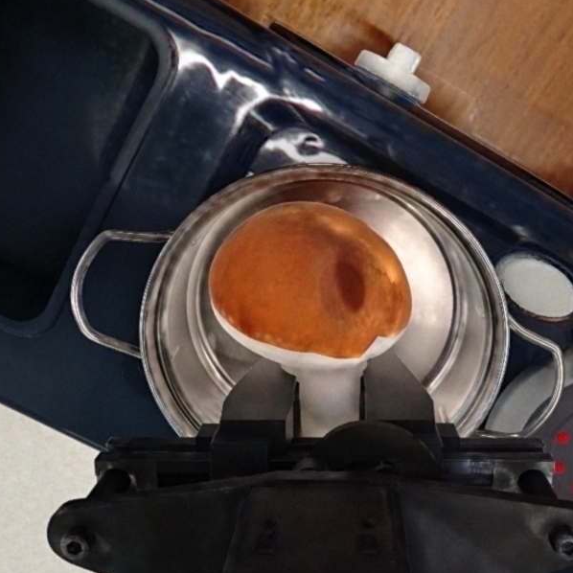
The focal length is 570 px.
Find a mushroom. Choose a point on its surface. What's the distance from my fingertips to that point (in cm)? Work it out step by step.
Where the fingertips would meet: pixel (330, 388), depth ≈ 17.1 cm
Mushroom: pixel (264, 283), depth ≈ 12.1 cm
Forward = object depth − fingertip depth = 12.1 − 17.1 = -5.0 cm
Right of the fingertips ≈ -1.3 cm
Down from the fingertips ≈ -3.4 cm
Straight-line distance = √(forward² + right² + down²) = √((-5.0)² + (-1.3)² + (-3.4)²) = 6.2 cm
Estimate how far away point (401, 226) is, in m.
0.176
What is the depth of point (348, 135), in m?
0.176
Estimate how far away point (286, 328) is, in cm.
11.9
